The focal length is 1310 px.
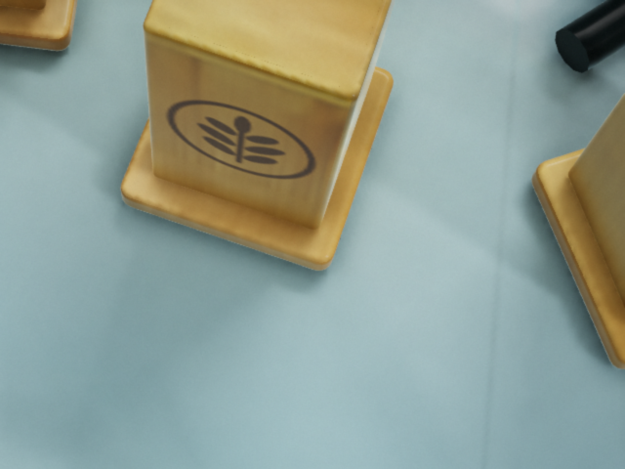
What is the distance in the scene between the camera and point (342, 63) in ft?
0.807

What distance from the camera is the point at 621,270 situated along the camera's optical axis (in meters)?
0.308

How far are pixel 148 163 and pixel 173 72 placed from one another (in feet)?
0.202

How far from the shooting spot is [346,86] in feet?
0.802

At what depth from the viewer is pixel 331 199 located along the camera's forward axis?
0.317m

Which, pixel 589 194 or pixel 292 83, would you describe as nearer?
pixel 292 83

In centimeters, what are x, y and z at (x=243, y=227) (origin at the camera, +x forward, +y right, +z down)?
(31.3, -1.6, -0.2)

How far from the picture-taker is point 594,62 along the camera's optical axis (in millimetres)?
335

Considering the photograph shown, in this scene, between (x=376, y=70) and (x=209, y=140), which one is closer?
(x=209, y=140)

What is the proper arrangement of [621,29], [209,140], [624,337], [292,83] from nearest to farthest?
[292,83]
[209,140]
[624,337]
[621,29]

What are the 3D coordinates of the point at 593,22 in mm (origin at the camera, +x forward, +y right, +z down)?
(334, 71, -54)

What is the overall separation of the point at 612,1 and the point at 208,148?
4.70 inches

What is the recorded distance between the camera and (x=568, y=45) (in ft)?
1.106

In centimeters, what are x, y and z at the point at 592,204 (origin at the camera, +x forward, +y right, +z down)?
(31.4, 6.7, -0.7)

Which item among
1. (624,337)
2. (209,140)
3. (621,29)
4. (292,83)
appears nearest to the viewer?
(292,83)

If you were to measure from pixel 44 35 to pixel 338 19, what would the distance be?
4.15 inches

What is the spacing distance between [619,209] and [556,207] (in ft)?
0.082

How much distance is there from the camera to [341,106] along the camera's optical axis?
0.248 m

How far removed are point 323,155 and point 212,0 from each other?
0.139 ft

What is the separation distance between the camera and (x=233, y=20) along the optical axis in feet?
0.809

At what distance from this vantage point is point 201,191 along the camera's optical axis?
31.3 cm

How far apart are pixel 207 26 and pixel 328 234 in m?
0.082

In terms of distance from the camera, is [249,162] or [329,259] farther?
[329,259]
